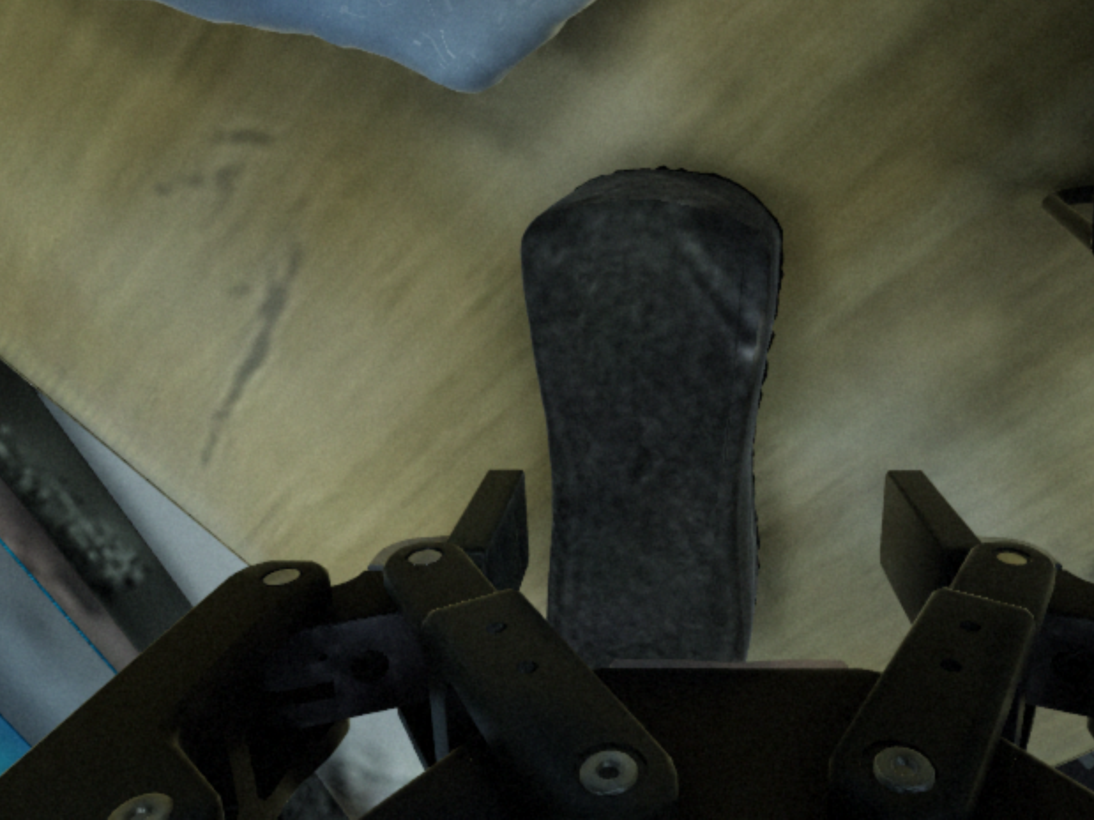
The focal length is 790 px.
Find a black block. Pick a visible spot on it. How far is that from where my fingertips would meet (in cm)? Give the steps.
Where the fingertips would meet: at (702, 502), depth ≈ 17.1 cm
Black block: at (640, 311), depth ≈ 15.7 cm
Ahead = object depth − fingertip depth = 15.7 − 17.1 = -1.4 cm
Right of the fingertips ≈ -1.3 cm
Down from the fingertips ≈ -4.0 cm
Total distance = √(ahead² + right² + down²) = √((-1.4)² + (-1.3)² + (-4.0)²) = 4.4 cm
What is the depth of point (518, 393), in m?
0.204
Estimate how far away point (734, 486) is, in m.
0.172
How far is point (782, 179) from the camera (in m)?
0.171
